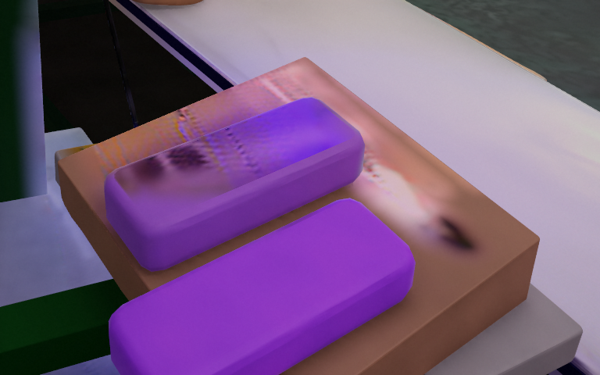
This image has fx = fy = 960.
Q: So is the dark cord at pixel column 123, row 66 further from the camera than 27 centimetres, would you say?
A: Yes
Q: Is the spot at pixel column 251, row 176 more than 30 centimetres from where the picture was taken?
A: Yes
Q: How much is the distance from the dark cord at pixel column 123, row 66 to the purple block at pixel column 230, row 323 in centimeters? A rough figure will do. Number only.
A: 37
Q: Is the purple block at pixel column 230, row 323 more distant from the camera than 80 centimetres?
A: No
